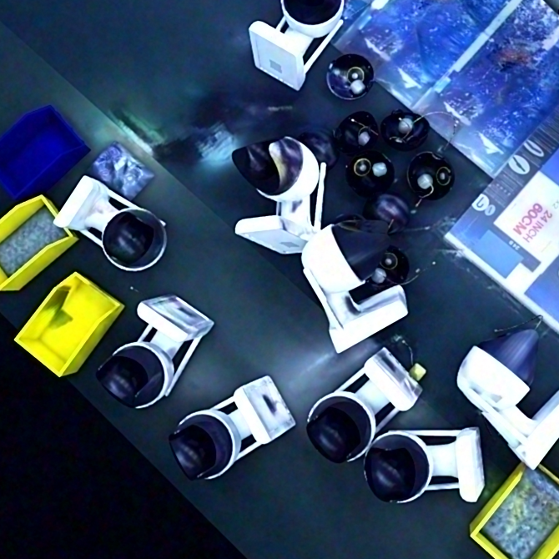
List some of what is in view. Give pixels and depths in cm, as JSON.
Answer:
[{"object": "housing", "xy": [339, 263], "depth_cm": 132.1}, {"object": "black dome cover", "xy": [422, 165], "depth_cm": 146.4}]

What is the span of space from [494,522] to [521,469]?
0.364 feet

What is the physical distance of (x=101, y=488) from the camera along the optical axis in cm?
229.2

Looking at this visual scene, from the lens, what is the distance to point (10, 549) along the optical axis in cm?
232.0

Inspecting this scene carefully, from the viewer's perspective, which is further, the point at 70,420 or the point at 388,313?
the point at 70,420

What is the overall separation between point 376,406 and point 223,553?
101.7cm

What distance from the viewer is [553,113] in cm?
144.3

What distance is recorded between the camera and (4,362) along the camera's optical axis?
236.6 centimetres

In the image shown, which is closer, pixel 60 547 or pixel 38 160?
pixel 38 160

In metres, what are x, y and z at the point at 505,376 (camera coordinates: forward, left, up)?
(1.315, -0.372, -0.159)

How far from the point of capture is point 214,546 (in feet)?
7.32

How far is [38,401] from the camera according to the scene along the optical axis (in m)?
2.34

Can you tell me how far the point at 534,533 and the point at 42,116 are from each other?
118.6cm

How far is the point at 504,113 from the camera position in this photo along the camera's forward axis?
57.39 inches

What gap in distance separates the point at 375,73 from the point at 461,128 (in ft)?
0.64

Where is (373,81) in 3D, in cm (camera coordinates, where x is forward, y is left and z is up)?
(145.8, -17.4, 36.8)

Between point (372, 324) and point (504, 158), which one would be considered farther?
point (504, 158)

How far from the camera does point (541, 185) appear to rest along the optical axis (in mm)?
1438
